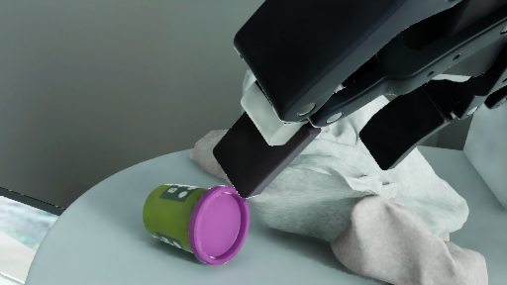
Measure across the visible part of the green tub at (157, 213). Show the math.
Actual span ≈ 3.8 cm
Edges: (164, 241), (180, 185)
Apparent span = √((180 - 164)² + (241 - 185)²) = 58 px
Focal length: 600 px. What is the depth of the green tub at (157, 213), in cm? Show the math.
Depth = focal length × actual span / apparent span = 600 × 3.8 / 58 = 39.3 cm
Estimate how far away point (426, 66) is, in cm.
16.5
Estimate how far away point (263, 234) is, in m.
0.451
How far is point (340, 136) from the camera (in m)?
0.413
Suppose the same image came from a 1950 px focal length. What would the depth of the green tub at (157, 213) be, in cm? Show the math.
Depth = focal length × actual span / apparent span = 1950 × 3.8 / 58 = 127.8 cm
